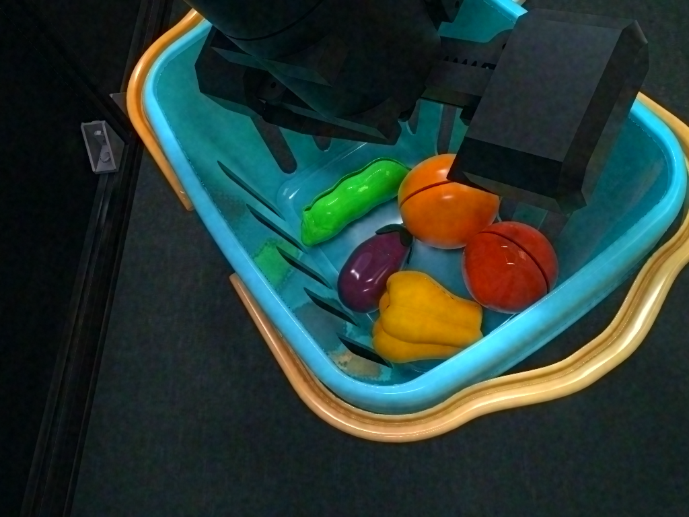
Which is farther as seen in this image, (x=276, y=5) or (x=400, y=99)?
(x=400, y=99)

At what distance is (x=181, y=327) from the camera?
375 millimetres

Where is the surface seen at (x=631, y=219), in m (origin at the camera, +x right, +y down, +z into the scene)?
(0.124, -0.017, 0.242)

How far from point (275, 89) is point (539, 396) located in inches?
6.58

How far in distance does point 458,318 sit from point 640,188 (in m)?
0.108

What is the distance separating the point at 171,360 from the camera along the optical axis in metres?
0.365

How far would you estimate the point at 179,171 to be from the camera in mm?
263

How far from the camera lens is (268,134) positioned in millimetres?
433

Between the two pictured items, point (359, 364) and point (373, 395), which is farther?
point (359, 364)

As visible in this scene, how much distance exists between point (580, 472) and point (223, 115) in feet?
0.932

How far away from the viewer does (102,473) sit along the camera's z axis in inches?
13.44

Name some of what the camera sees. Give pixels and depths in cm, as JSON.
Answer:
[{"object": "red toy fruit", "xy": [543, 261], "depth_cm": 29.6}, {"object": "yellow pepper", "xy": [432, 326], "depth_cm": 28.9}, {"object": "green toy vegetable", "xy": [362, 188], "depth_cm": 35.7}, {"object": "purple eggplant", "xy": [356, 281], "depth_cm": 32.5}]

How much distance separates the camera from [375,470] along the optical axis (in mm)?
312

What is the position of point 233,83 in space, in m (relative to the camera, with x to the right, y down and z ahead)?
(-0.050, -0.078, 0.249)

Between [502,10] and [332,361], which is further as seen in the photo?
[502,10]

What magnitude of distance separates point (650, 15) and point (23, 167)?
0.450m

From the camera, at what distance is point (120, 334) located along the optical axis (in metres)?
0.382

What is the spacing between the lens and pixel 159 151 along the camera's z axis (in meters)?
0.281
